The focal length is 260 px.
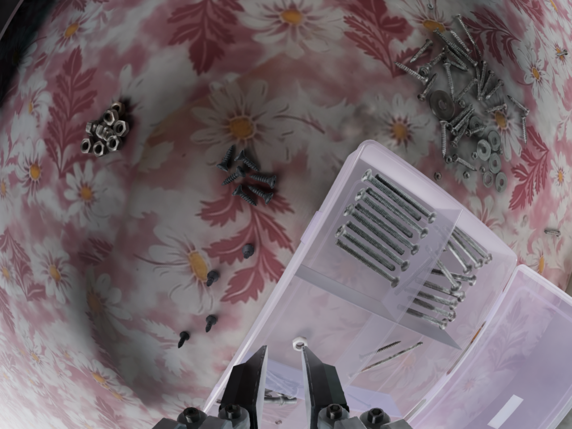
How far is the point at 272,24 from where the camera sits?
0.14 meters

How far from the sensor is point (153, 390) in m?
0.18

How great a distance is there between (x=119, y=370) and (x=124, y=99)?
0.23 meters

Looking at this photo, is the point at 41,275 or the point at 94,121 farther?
the point at 41,275

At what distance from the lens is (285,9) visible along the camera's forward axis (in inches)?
5.58

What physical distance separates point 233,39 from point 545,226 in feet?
1.10

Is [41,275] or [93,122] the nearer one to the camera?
[93,122]

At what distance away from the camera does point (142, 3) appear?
133 millimetres

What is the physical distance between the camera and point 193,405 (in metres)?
0.19

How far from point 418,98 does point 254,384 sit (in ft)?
0.63

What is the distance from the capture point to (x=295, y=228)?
0.544ft

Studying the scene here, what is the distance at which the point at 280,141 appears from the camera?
0.515ft

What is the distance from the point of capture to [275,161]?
159 millimetres

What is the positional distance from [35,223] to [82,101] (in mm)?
114

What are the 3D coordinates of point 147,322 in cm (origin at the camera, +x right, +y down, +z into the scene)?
(-10.7, 8.4, 17.2)

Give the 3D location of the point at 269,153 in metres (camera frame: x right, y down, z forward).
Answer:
(-0.010, -0.037, 0.158)
